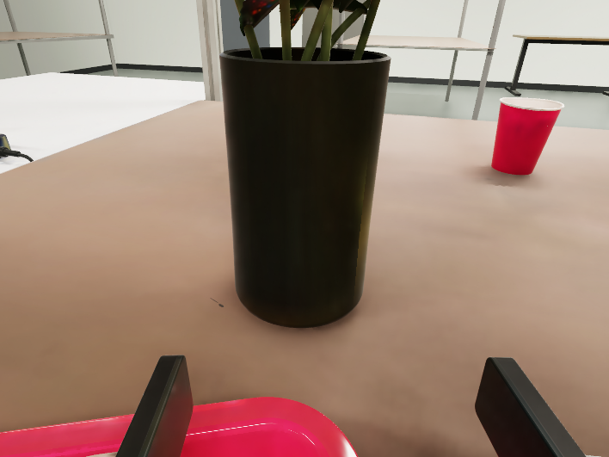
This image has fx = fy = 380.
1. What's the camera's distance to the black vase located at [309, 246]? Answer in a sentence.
From the viewpoint of this photo, the black vase located at [309, 246] is 218 mm away.
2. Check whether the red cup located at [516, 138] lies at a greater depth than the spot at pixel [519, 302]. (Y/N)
Y.
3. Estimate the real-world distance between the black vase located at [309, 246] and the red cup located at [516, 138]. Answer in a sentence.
Measured point to point, the black vase located at [309, 246] and the red cup located at [516, 138] are 400 mm apart.
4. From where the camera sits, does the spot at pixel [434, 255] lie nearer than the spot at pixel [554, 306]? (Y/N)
N.
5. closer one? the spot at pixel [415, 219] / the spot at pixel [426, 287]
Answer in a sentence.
Out of the spot at pixel [415, 219] and the spot at pixel [426, 287], closest to the camera is the spot at pixel [426, 287].
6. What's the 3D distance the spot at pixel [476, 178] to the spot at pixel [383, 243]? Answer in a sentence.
The segment joining the spot at pixel [476, 178] and the spot at pixel [383, 243] has a length of 227 mm.
